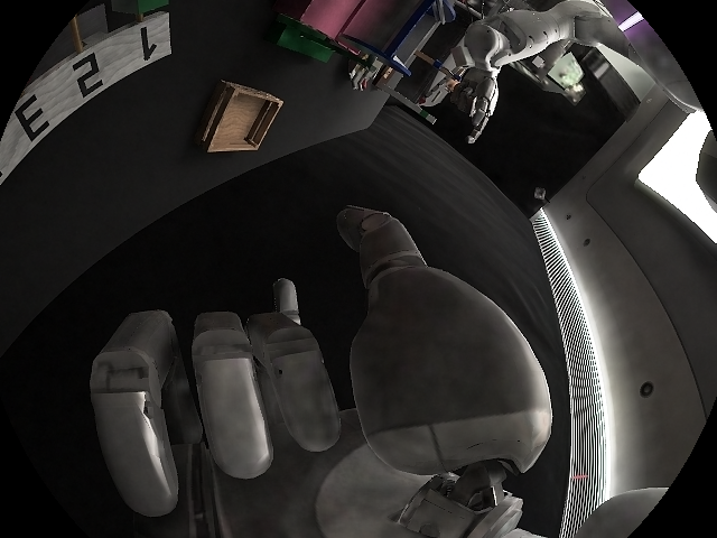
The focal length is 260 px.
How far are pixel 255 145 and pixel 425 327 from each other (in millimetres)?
406

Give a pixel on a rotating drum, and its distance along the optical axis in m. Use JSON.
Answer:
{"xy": [393, 20], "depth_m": 0.195}

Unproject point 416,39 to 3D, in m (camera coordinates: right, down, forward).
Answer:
(0.080, -0.318, 0.259)

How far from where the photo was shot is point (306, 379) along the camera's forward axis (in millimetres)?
61

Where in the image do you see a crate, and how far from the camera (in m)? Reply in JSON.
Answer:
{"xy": [238, 113], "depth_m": 0.299}

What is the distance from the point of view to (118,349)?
3.5 centimetres

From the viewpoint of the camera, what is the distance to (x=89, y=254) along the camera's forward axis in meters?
0.200

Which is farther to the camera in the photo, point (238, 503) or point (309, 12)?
point (309, 12)

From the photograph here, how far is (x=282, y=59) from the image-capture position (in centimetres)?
28.8

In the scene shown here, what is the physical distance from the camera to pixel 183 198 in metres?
0.329

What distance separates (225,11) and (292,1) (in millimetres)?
76

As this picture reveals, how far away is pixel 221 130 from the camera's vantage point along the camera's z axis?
29.6cm

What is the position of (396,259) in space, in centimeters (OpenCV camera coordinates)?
(1.2, -0.3, 8.4)

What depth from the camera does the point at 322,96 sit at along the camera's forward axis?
18.41 inches

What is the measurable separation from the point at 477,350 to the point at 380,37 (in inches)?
12.58

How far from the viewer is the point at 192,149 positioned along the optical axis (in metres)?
0.278

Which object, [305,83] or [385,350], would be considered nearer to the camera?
[385,350]

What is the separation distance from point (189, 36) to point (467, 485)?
34.5 centimetres
